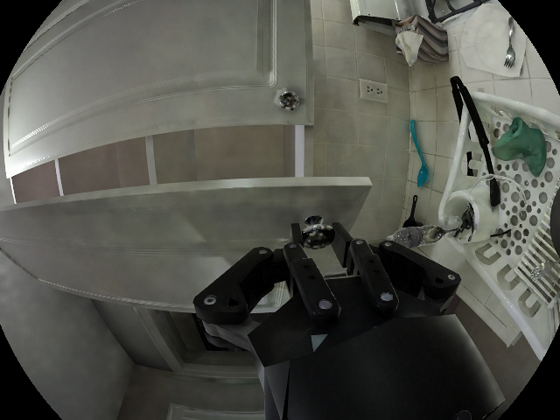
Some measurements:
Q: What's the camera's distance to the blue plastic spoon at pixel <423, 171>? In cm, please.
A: About 57.9 cm from the camera.
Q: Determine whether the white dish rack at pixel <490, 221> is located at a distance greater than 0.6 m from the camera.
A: No
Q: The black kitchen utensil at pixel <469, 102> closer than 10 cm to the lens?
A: No
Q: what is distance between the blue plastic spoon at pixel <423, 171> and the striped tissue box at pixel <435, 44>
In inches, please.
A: I get 16.4 in.
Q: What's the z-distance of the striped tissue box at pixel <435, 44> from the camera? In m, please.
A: 0.328 m or so.
